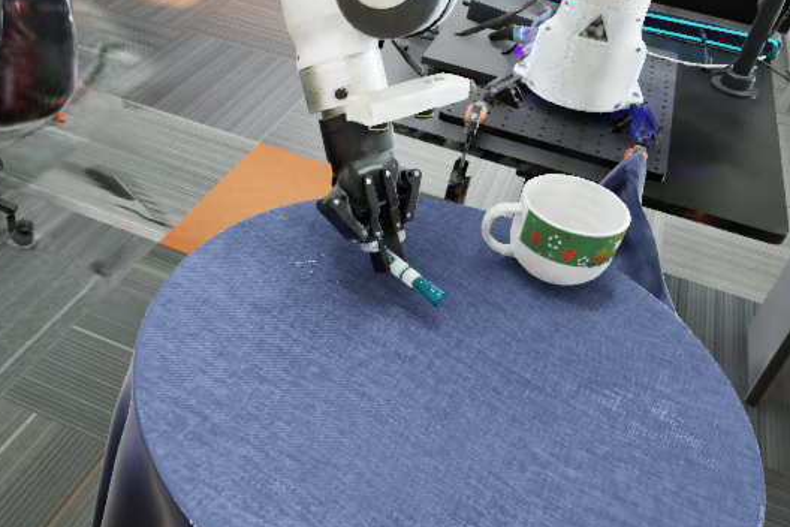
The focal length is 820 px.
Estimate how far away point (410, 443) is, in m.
0.74
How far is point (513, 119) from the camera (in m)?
1.14
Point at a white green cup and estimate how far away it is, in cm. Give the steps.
Pixel: (570, 220)
Endpoints: (519, 199), (611, 259)
Span in the image = √((611 − 519)² + (259 − 199)²) = 110 px
Actual span ≈ 12.0 cm
Depth = focal length × actual span ÷ span in the image = 820 × 12.0 ÷ 110 = 89.5 cm
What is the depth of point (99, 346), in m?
1.81
